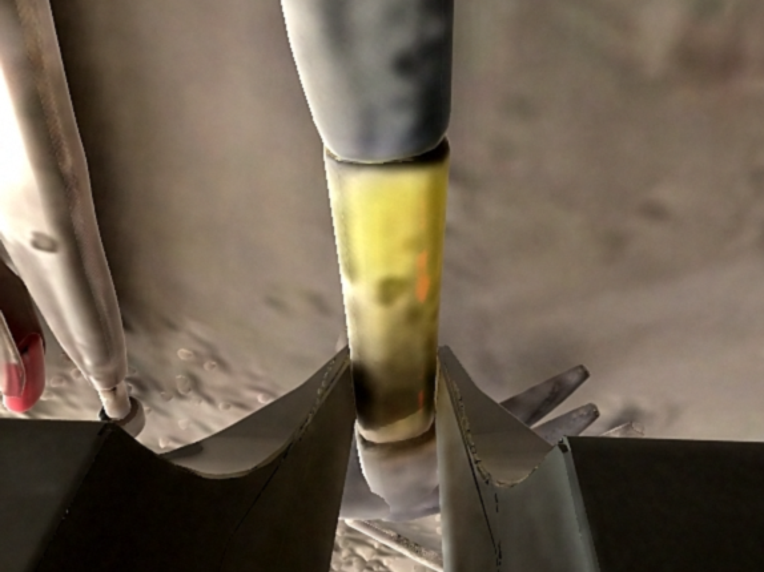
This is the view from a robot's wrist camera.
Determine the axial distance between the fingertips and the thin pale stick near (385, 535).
0.7 cm
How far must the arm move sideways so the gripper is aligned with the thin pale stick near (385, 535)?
Left by 1.1 cm
